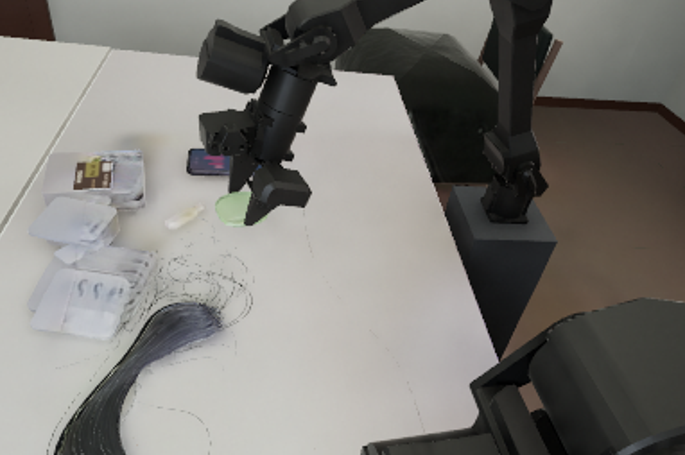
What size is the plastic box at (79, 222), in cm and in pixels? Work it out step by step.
Actual size ≈ 8.1 cm
Opposite edges: (40, 215), (105, 228)
Size in the image = √((105 − 40)² + (228 − 215)²) = 66 px
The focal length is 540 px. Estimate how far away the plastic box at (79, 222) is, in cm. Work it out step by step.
Depth = focal length × actual size ÷ size in the image = 540 × 8.1 ÷ 66 = 66.3 cm
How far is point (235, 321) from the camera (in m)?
0.62
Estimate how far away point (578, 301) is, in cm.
184.0
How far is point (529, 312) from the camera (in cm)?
176.1
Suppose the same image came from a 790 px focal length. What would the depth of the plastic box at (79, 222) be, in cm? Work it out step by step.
Depth = focal length × actual size ÷ size in the image = 790 × 8.1 ÷ 66 = 97.0 cm
